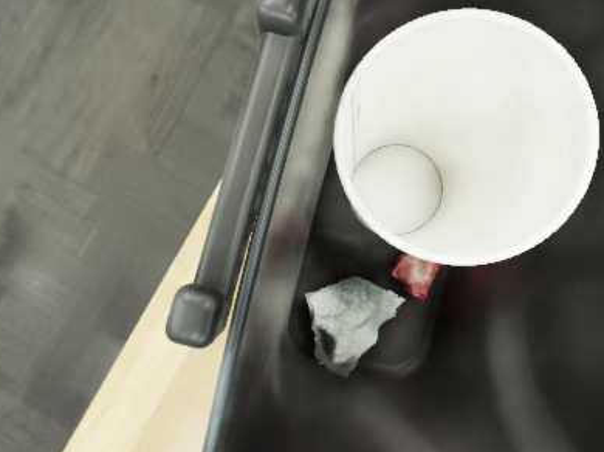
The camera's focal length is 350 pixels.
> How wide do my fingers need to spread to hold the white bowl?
8.8 centimetres
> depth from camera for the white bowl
15.4 centimetres
